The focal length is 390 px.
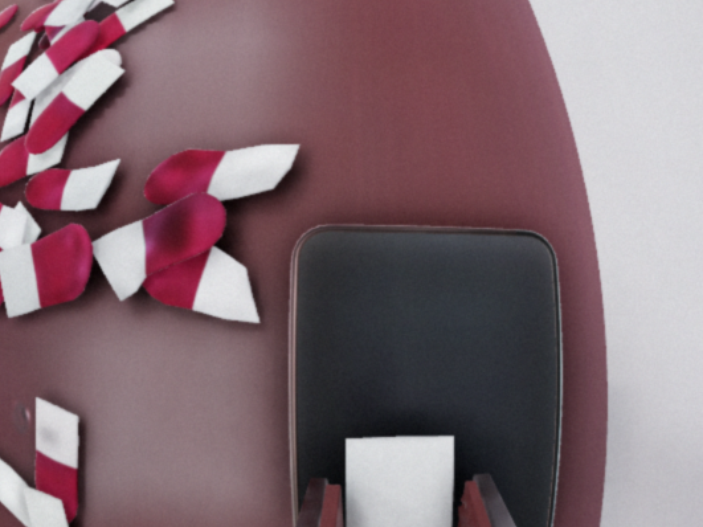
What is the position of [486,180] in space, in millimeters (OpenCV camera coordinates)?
(46, -29, 125)

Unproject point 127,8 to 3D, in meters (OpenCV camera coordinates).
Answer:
(-0.114, -0.128, 0.143)

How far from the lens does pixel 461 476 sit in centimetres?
9.4

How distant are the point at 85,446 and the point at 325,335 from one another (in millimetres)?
101

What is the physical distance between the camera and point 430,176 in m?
0.125

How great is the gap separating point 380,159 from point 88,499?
165 mm

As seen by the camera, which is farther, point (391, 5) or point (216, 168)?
point (391, 5)

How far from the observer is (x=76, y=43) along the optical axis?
5.21 inches

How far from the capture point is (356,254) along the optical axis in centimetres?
10.7

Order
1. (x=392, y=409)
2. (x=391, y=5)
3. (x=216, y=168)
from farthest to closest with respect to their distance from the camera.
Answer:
1. (x=391, y=5)
2. (x=216, y=168)
3. (x=392, y=409)

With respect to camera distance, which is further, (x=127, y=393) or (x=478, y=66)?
(x=478, y=66)

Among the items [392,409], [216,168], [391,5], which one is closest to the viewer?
[392,409]

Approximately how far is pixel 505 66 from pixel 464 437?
13.9cm

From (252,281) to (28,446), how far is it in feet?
0.397

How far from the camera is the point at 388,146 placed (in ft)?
0.419

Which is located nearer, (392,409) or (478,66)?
(392,409)

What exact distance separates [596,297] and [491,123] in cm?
7.3

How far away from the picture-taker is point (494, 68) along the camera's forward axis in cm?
13.6

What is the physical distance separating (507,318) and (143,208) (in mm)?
125

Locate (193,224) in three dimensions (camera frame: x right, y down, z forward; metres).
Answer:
(-0.049, -0.012, 0.113)

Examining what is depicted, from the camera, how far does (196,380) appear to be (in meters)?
0.112

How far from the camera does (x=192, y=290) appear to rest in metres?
0.114

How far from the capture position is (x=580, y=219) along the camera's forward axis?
0.122m
